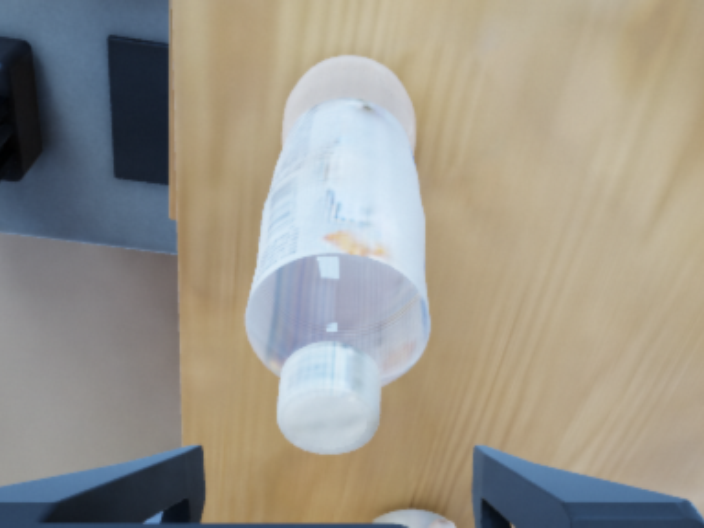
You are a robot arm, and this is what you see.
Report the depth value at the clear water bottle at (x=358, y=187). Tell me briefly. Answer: About 26.0 centimeters.
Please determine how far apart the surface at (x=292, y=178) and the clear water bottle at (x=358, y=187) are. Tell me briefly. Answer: Somewhere around 2.7 centimeters.
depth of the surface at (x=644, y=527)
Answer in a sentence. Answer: I'd say 10.0 centimeters.
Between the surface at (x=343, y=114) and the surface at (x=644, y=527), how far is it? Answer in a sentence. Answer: I'd say 23.0 centimeters.
